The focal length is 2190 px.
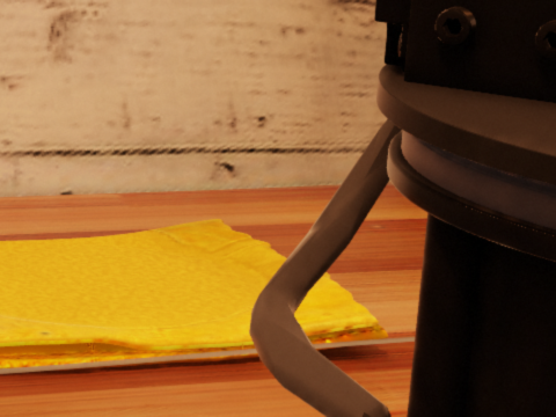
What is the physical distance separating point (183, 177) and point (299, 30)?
61 millimetres

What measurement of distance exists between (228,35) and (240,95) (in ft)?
0.067

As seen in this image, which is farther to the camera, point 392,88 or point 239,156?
point 239,156

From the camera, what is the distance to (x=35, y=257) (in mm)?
590

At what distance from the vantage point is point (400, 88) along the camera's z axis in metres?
0.255

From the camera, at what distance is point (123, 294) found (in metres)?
0.557

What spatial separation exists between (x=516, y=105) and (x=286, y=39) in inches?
18.23

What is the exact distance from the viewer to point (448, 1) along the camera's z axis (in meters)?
0.256

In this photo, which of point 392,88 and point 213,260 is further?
point 213,260

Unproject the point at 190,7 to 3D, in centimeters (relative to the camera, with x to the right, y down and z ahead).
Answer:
(-2.8, -6.4, 69.5)

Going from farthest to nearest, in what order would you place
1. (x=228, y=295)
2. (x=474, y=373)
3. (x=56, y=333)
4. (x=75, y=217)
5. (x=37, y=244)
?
(x=75, y=217)
(x=37, y=244)
(x=228, y=295)
(x=56, y=333)
(x=474, y=373)

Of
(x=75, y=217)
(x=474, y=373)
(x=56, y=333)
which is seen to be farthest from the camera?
(x=75, y=217)

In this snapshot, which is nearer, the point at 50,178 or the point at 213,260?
the point at 213,260

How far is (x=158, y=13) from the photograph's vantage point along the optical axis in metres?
0.692

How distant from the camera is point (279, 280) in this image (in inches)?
12.09

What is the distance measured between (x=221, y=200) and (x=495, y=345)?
453 millimetres

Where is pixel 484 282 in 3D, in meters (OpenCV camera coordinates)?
(0.023, 0.008, 0.247)

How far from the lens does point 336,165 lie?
72.9 centimetres

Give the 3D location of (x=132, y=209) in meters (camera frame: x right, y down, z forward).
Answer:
(-0.045, 0.000, 0.679)

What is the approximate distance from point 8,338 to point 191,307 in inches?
2.29

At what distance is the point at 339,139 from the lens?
727mm

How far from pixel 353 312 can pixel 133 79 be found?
0.184 metres

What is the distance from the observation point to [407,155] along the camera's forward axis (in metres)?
0.259
